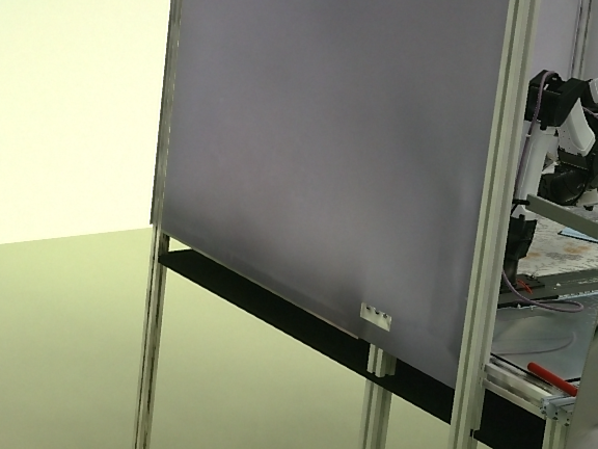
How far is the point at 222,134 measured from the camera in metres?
4.725

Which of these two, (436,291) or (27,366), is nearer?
(436,291)

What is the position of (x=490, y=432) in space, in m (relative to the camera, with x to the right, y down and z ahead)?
(0.356, 0.387, 4.172)

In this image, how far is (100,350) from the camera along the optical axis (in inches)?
241.73

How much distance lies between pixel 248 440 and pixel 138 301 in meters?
1.024

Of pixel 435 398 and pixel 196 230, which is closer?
pixel 435 398

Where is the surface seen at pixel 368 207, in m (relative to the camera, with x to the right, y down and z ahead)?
(0.134, -0.033, 4.353)

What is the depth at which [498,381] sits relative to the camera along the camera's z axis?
4131 mm

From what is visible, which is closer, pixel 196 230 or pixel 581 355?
pixel 581 355

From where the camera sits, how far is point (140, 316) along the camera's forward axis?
21.133 ft

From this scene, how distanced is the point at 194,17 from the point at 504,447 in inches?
48.32

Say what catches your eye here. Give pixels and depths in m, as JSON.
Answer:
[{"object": "red marker", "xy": [554, 378], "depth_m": 4.047}]

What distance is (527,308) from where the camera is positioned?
4481 mm

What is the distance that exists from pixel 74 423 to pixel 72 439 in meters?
0.101

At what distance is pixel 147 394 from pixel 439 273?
3.639 feet

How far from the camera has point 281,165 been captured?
4567 millimetres

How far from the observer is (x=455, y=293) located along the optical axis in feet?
13.670

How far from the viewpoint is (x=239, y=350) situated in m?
6.259
